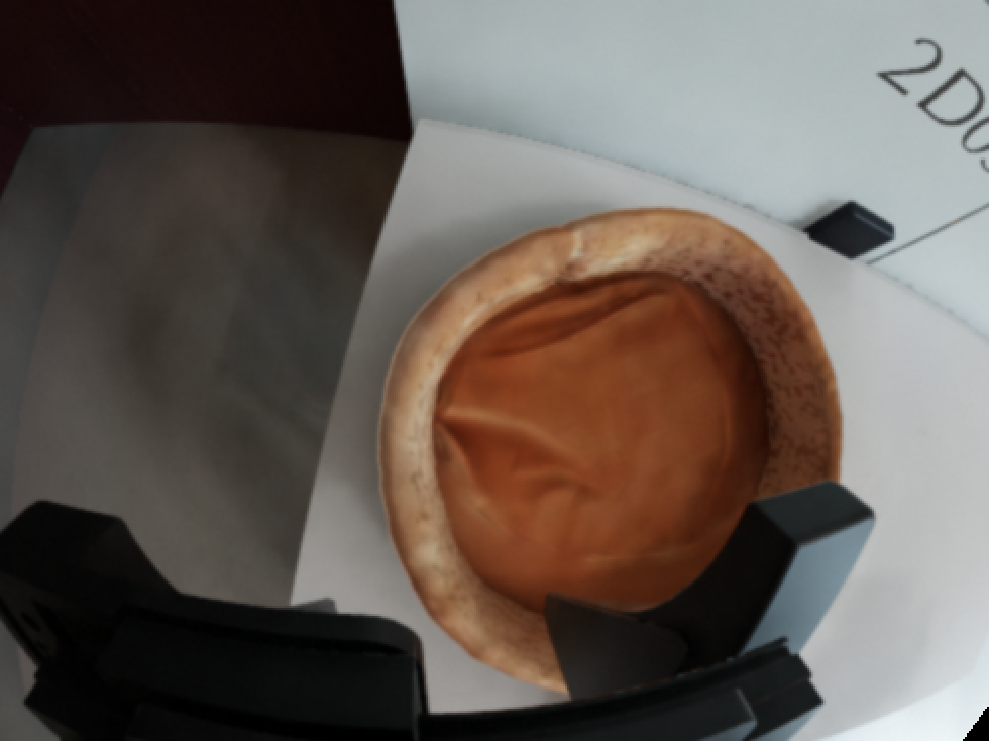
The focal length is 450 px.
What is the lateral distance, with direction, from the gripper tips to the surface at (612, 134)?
107 millimetres right
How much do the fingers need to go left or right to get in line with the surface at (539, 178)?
64 millimetres right
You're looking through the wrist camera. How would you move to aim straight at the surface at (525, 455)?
45 millimetres right / 10 millimetres up
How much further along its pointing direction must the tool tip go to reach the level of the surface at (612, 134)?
154 millimetres
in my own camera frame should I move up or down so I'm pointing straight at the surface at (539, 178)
Up
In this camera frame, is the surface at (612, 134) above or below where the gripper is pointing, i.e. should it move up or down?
Up
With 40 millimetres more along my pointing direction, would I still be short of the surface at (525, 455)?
Yes
